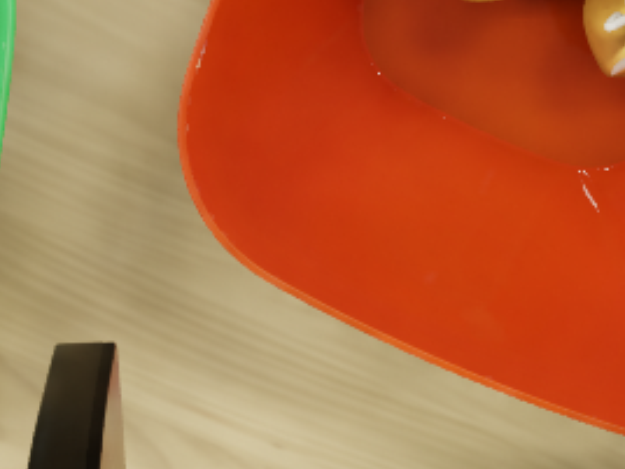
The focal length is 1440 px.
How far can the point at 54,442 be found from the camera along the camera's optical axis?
13.2cm

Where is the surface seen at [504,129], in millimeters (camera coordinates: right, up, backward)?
(57, 31, -437)

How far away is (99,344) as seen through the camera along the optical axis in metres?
0.154

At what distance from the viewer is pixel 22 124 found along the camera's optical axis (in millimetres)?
429

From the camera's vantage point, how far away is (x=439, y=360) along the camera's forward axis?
1.227 ft

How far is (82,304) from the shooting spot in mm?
450

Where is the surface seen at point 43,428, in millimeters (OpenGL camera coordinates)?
(-26, -18, -135)

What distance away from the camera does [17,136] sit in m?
0.430

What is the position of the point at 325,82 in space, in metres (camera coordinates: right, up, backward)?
(0.003, 0.043, -0.414)

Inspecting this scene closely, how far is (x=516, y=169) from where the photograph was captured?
1.432 ft

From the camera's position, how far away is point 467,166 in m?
0.430

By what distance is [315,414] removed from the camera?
1.541 ft
